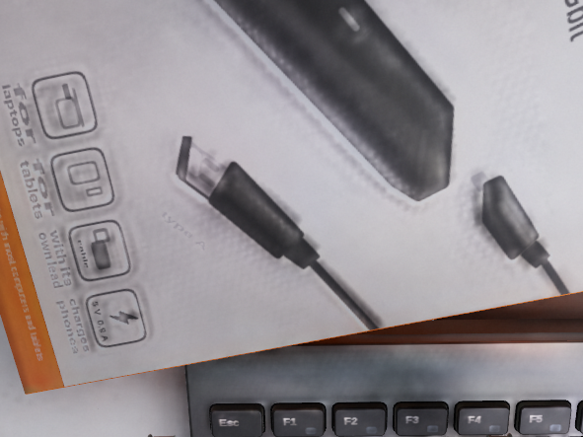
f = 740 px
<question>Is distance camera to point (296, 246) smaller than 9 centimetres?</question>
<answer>no</answer>
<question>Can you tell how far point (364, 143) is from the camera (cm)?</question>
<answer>Maybe 18.4 centimetres.</answer>
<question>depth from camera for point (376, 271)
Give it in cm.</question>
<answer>The camera is 18.9 centimetres from point (376, 271).</answer>
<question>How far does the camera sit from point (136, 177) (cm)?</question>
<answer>Close to 18.8 centimetres.</answer>
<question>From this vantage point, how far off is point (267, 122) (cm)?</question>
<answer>About 18.4 centimetres.</answer>
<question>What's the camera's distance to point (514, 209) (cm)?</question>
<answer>It's about 18.5 centimetres away.</answer>
